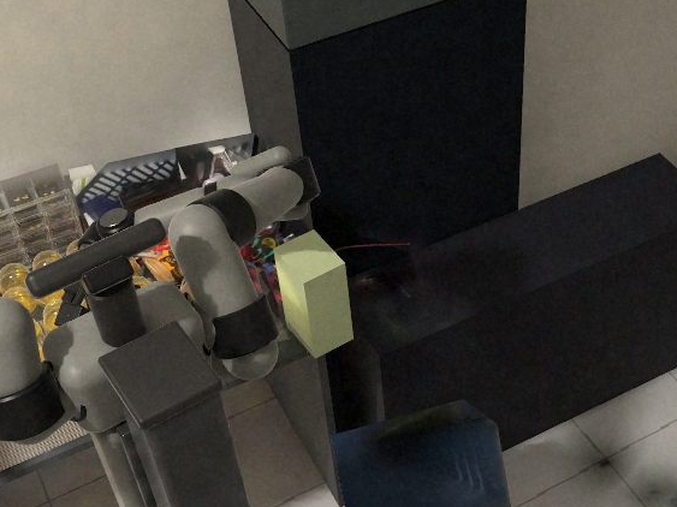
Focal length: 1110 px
Input: please estimate depth for the yellow green box @ (313,275)
Use centimeters.
Output: About 192 cm.
Input: please estimate depth for the point at (336,389)
Use centimeters.
Output: About 256 cm.
Input: please estimate depth for the point at (268,379)
Use centimeters.
Output: About 287 cm.
Input: please estimate depth for the point at (379,330)
Use centimeters.
Output: About 229 cm.
Input: please estimate depth for the point at (300,472)
Use centimeters.
Output: About 270 cm.
Input: please estimate depth for the point at (352,485)
Use centimeters.
Output: About 217 cm.
Input: Give me the range from the camera to the point at (372,273). Use centimeters.
Output: About 241 cm.
